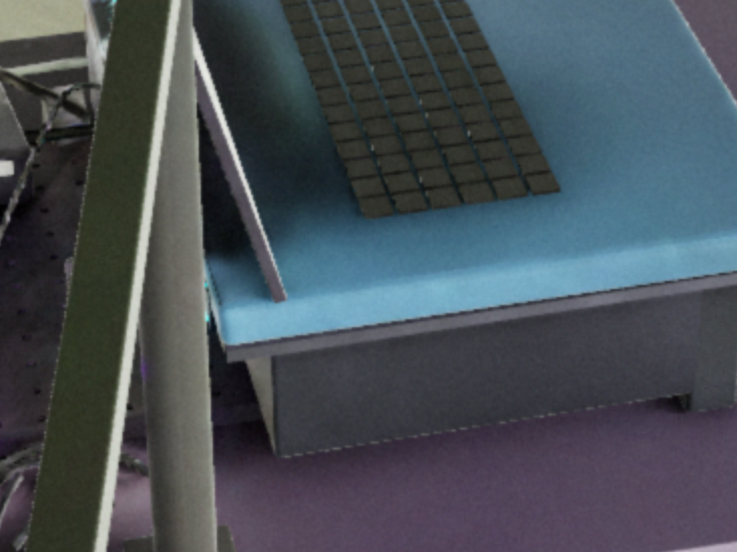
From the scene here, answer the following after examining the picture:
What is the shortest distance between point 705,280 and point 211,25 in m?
0.360

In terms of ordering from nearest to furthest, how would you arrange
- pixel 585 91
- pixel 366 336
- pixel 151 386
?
pixel 151 386 < pixel 366 336 < pixel 585 91

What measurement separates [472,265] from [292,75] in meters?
0.214

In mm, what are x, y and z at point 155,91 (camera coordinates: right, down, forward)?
(-85, -74, 1065)

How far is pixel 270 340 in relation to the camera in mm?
1419

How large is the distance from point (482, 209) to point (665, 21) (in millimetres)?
227

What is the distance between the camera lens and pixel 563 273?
1431mm

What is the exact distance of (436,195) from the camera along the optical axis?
1.474 m

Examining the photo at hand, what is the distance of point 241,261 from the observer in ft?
4.693

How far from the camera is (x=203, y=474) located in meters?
1.358

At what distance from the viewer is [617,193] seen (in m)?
1.479

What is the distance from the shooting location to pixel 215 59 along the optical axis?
1.592m

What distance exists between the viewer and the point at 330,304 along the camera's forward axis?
4.618 feet

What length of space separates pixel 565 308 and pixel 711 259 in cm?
8.3

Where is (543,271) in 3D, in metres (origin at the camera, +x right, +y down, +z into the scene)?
(0.093, -0.002, 1.428)

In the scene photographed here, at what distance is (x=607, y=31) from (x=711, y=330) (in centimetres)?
21.9

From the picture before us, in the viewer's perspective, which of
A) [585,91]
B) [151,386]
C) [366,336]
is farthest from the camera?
[585,91]

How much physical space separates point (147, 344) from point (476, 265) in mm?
210

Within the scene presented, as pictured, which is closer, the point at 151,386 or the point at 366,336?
the point at 151,386

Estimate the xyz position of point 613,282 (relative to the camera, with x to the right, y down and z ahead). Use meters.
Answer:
(0.132, 0.003, 1.443)

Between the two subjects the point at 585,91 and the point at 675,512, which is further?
the point at 585,91

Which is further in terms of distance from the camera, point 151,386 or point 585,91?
point 585,91

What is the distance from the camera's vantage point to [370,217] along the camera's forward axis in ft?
4.792
